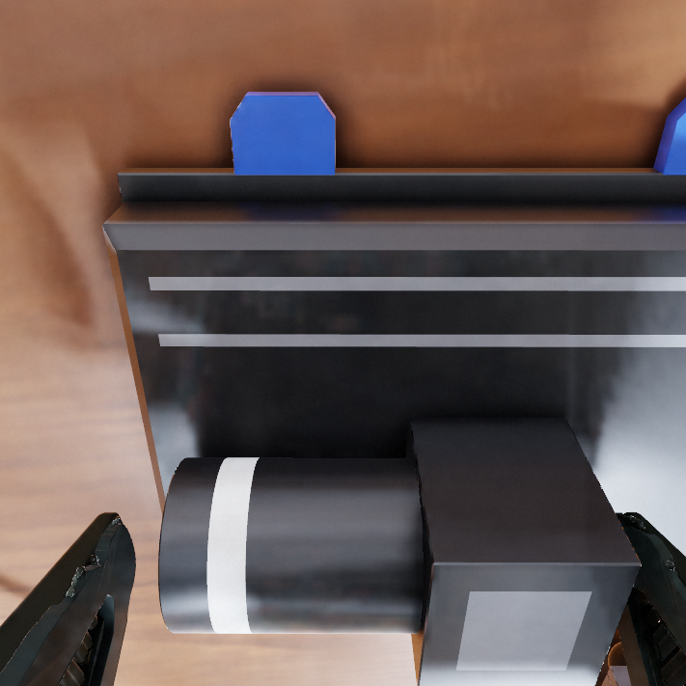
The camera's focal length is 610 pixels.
Q: Next, the distance between point (181,482) and point (535,210). (Unit: mm)
A: 77 millimetres
Q: Given 80 millimetres, is point (219,164) nearer the camera than that? (yes/no)
A: no
Q: Tell me the distance from the viewpoint to point (535,210). (Unit: mm)
A: 106 millimetres
Q: Tell me the distance from the viewpoint to point (418,676). (Unit: mm)
A: 102 millimetres
Q: what depth is point (181,482) at
(Unit: mm)
A: 102 millimetres
Q: How far away does point (44,262) sit from the point where this was shot? (Unit: mm)
A: 122 millimetres
Q: What's the z-distance of point (343,213) from the camera? (Unit: mm)
A: 104 millimetres
Q: please estimate depth for point (562,427)
(Unit: mm)
A: 113 millimetres
